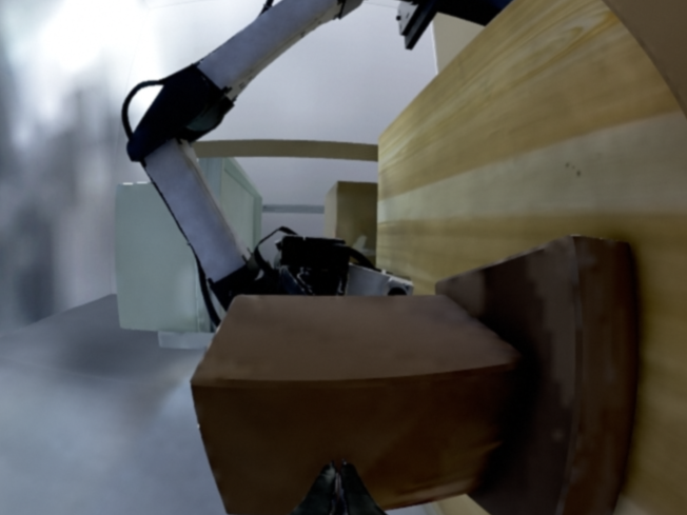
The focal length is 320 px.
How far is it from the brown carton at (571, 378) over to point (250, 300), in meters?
Looks like 0.190 m.
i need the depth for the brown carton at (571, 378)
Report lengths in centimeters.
10.6 cm, roughly.
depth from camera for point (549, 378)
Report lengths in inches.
I'd estimate 4.7 in.
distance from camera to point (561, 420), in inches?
Estimated at 4.2 in.
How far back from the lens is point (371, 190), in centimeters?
Roughly 76.1 cm from the viewpoint.
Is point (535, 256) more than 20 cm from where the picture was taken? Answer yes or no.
No.
